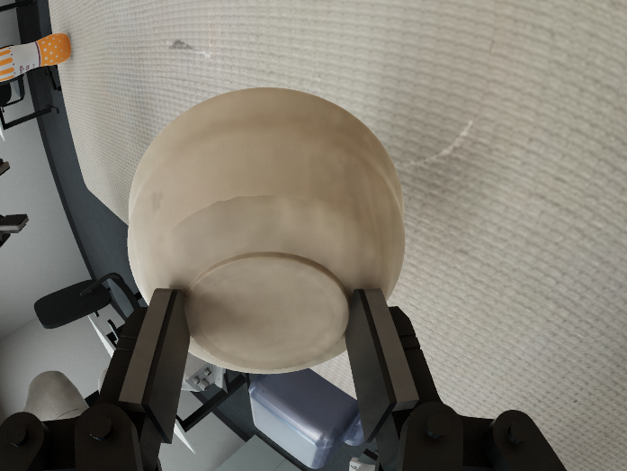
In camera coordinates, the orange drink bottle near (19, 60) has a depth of 15.5 inches.
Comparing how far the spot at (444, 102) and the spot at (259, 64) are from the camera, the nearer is the spot at (444, 102).
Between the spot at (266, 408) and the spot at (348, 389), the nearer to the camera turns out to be the spot at (348, 389).
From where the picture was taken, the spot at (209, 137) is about 3.5 inches away.
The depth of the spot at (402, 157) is 9.1 inches.
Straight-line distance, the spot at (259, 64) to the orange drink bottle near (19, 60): 20.8 inches.
